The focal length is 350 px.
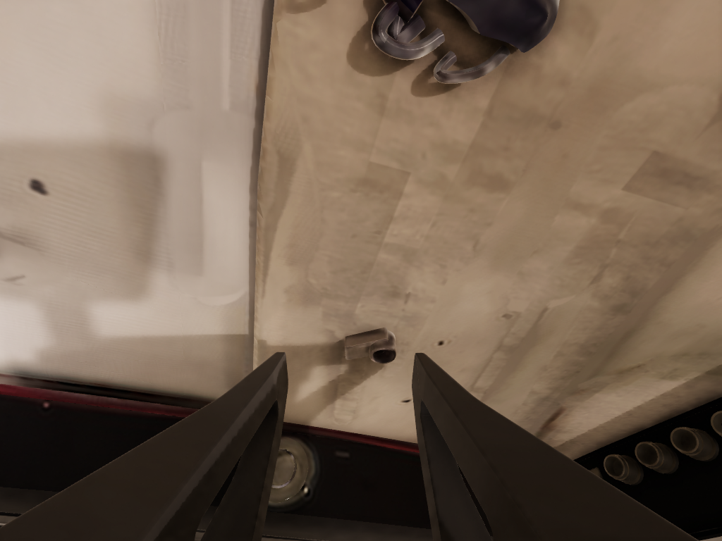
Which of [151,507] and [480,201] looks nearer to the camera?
[151,507]

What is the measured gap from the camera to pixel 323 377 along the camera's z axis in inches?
5.47

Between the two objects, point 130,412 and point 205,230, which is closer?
point 205,230

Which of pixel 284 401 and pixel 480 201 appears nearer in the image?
pixel 480 201

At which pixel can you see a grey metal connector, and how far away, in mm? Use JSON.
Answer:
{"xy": [378, 343], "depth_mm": 116}

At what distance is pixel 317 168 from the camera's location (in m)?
0.08

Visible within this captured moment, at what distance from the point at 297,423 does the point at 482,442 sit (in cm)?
12.2

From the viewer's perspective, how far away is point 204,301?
12.2cm

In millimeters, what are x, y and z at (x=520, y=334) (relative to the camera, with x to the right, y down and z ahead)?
(55, 22, 121)

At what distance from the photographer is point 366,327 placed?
119mm

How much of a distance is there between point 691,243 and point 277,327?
0.12 meters

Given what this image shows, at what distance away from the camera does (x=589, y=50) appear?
0.07m

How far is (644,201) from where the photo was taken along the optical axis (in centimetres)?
8.7

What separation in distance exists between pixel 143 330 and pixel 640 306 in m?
0.17

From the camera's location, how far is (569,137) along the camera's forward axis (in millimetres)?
77

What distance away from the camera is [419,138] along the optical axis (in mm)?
77

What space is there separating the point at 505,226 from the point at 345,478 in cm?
13.1

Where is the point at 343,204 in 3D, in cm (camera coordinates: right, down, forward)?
(-0.4, -1.6, 8.8)
